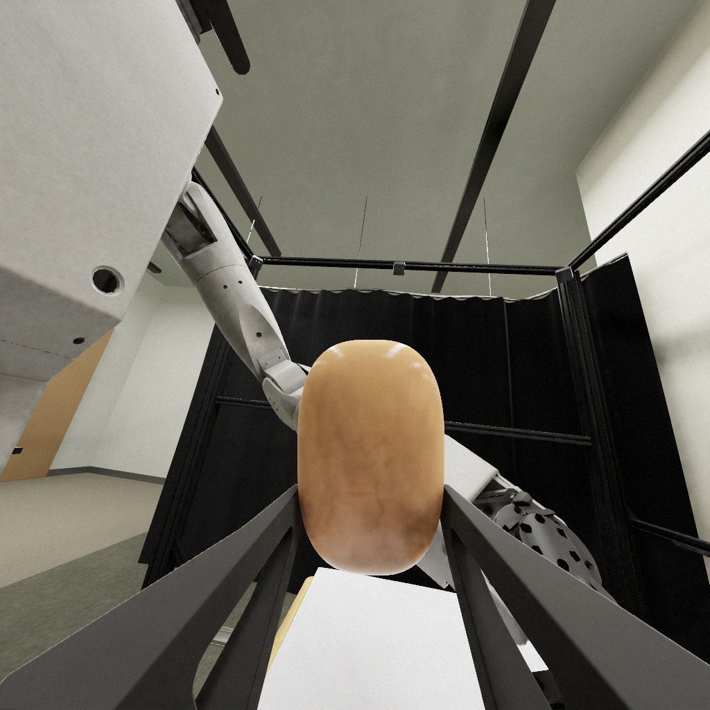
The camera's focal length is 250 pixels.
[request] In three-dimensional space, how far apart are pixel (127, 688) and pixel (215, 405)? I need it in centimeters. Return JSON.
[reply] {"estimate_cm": 161}
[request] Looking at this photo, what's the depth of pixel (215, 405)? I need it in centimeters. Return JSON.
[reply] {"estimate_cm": 142}
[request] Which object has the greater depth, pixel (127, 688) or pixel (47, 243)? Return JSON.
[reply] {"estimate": "pixel (47, 243)"}
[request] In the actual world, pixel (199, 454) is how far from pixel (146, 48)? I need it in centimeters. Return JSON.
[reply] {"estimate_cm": 150}
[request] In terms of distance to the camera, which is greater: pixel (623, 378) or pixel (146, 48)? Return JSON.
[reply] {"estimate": "pixel (623, 378)"}
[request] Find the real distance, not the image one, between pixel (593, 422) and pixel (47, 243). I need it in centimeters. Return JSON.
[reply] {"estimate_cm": 178}
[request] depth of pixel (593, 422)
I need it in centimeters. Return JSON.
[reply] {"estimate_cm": 119}
